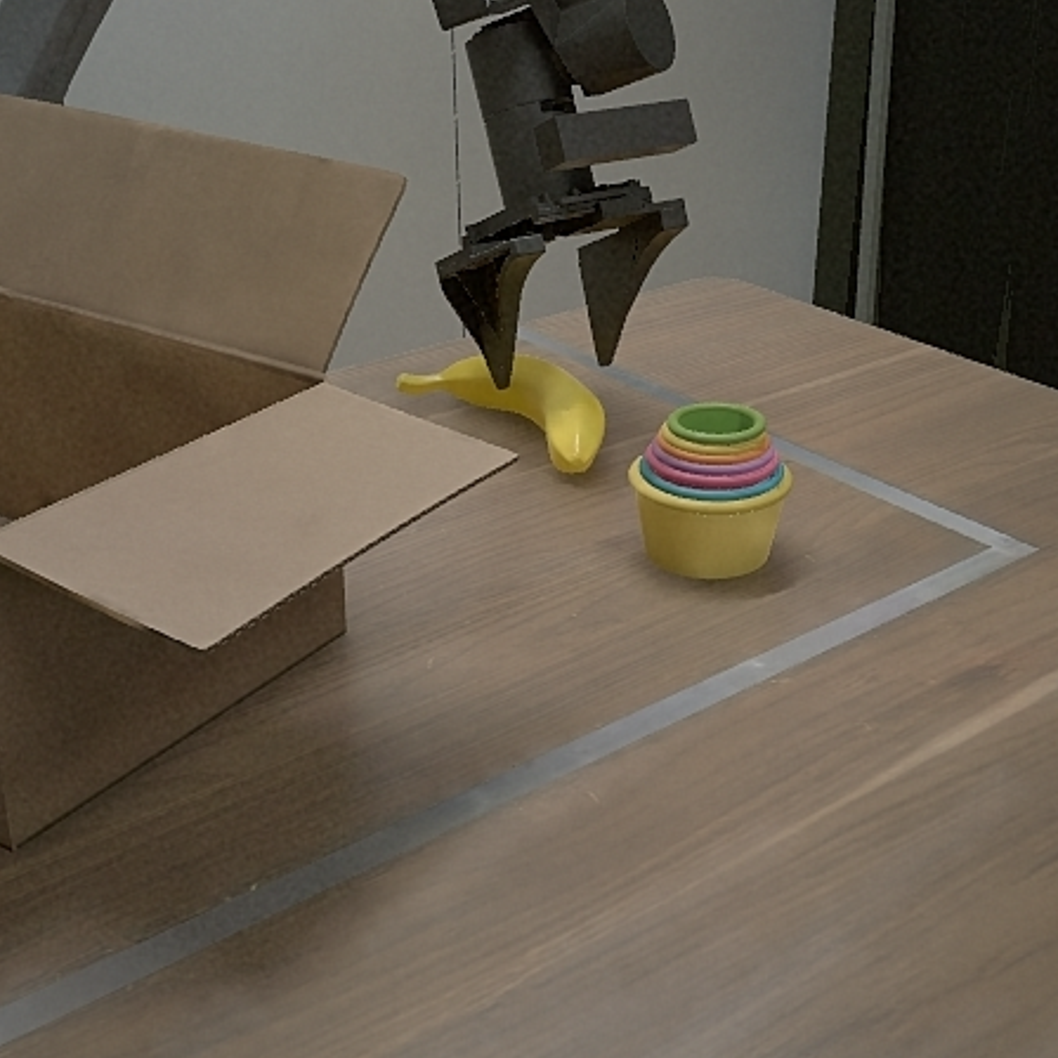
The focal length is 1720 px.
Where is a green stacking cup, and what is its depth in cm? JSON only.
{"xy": [707, 428], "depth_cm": 91.2}
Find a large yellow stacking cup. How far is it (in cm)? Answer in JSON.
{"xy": [683, 525], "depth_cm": 87.8}
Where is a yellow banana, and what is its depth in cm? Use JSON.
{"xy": [553, 395], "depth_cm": 104.6}
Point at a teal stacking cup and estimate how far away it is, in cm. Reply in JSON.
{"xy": [643, 466], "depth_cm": 89.7}
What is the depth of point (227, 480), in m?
0.681
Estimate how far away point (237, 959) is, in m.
0.620
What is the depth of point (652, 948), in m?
0.630
